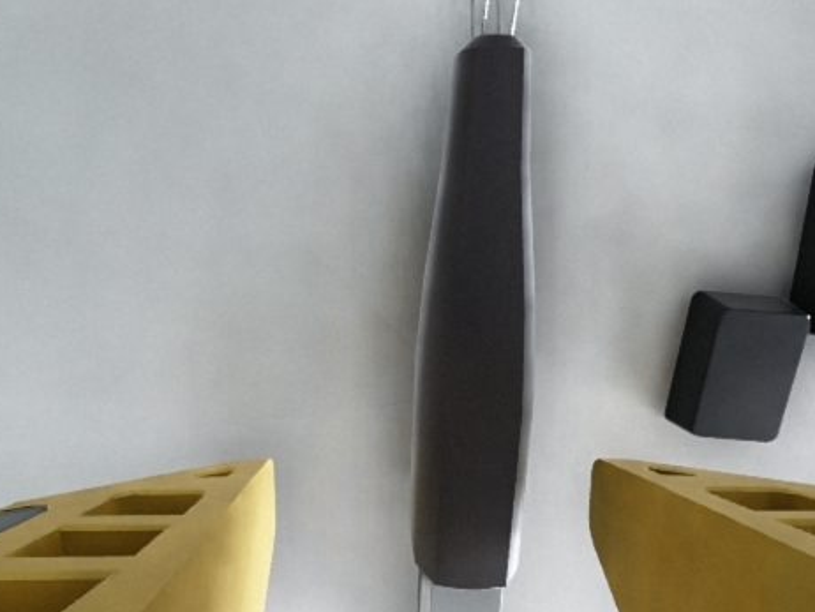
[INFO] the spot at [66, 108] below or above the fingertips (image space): above
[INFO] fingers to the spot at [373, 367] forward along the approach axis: 0.7 in
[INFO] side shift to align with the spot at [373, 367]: 0.4 in left
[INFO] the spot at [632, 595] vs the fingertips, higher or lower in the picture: lower
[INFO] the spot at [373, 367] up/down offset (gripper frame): 0.5 in up
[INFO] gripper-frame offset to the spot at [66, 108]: 2.6 in left, then 2.5 in up, then 0.7 in forward
